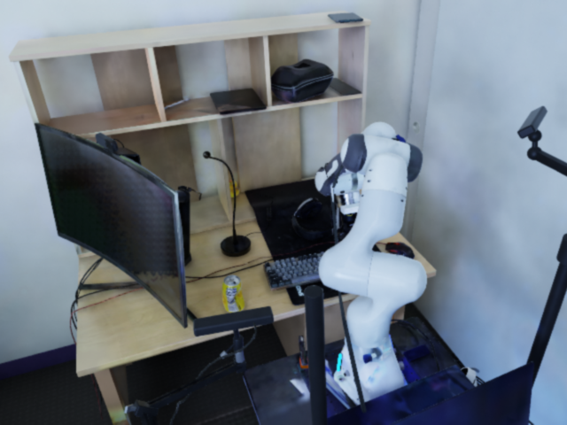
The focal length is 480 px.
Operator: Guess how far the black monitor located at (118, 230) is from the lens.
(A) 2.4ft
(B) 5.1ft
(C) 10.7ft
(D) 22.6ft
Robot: (B) 5.1ft
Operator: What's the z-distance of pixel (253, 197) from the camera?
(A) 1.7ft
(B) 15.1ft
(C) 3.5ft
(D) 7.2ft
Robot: (D) 7.2ft
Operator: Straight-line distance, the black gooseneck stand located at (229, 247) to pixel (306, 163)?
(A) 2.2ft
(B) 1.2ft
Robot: (A) 2.2ft
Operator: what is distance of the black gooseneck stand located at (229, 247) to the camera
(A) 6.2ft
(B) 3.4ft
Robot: (A) 6.2ft
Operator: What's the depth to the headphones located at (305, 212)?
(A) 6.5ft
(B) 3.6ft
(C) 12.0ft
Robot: (A) 6.5ft
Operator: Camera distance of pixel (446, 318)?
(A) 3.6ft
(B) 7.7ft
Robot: (B) 7.7ft
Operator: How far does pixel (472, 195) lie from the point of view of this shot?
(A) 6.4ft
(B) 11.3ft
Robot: (A) 6.4ft
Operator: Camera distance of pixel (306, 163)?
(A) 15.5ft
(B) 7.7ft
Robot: (B) 7.7ft
